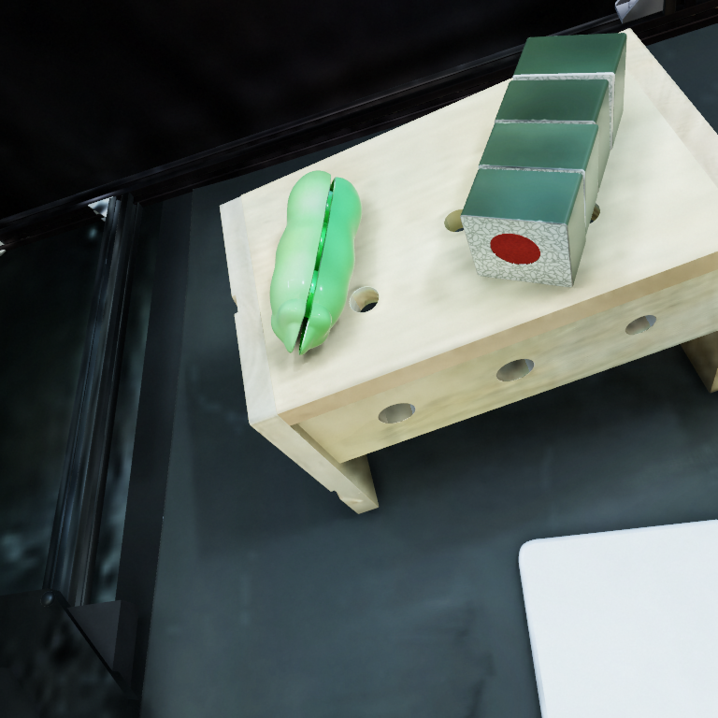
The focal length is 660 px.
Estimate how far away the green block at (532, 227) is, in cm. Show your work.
Physical span ≈ 4.5 cm
Edge pixels: (462, 225), (585, 230)
Span in the image = √((585 − 462)² + (230 − 225)²) = 123 px
Depth = focal length × physical span / span in the image = 660 × 4.5 / 123 = 24.1 cm
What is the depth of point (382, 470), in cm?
36.9
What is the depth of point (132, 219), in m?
0.55
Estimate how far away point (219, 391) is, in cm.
43.4
